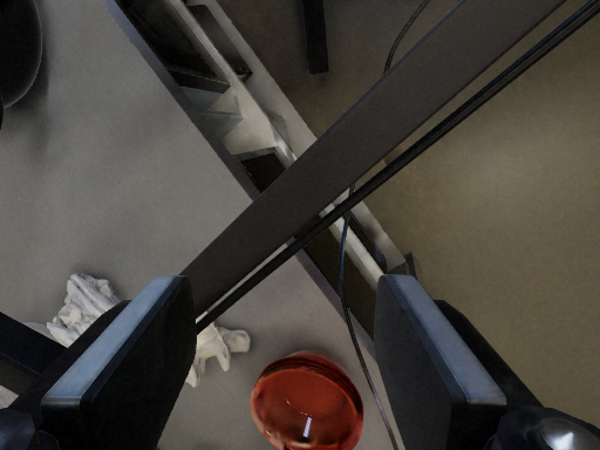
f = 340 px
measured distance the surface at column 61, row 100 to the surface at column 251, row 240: 20.5 inches
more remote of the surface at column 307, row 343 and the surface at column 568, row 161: the surface at column 568, row 161
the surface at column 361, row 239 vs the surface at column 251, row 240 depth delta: 38.6 inches
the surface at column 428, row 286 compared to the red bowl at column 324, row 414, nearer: the red bowl at column 324, row 414
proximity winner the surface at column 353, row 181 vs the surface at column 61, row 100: the surface at column 353, row 181
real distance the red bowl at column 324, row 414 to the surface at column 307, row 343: 4.4 inches
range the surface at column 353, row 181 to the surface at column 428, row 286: 55.1 inches
